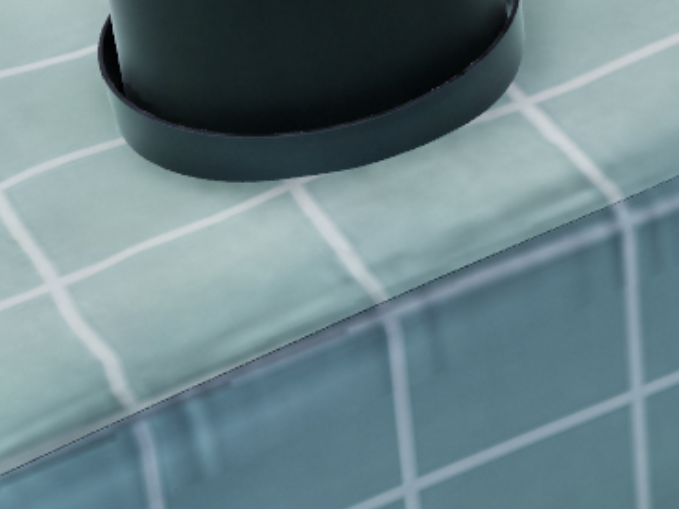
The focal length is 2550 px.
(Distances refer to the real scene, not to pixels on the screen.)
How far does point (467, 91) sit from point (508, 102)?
12 mm

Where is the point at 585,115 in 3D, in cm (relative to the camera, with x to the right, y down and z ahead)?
(4.5, -2.6, 47.1)

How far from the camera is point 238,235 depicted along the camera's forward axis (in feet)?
1.494

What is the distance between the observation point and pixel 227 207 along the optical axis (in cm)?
46.3

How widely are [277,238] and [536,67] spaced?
67mm

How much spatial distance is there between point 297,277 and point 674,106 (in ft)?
0.261

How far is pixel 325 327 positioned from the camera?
43.6 centimetres

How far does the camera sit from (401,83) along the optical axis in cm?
46.4

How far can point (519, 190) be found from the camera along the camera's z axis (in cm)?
45.5

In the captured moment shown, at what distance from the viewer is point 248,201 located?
46.3 cm

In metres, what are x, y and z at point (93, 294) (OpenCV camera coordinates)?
(-0.043, 0.007, 0.447)

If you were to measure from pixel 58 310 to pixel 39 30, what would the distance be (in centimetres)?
10.6

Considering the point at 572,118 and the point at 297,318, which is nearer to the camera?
the point at 297,318

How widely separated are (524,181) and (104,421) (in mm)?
89

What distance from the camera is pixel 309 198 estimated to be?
0.460 metres

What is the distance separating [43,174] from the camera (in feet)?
1.589

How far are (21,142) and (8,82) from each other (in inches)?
0.96

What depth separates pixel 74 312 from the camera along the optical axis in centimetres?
44.3

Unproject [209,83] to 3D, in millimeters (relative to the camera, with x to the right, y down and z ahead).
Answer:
(-24, -31, 463)
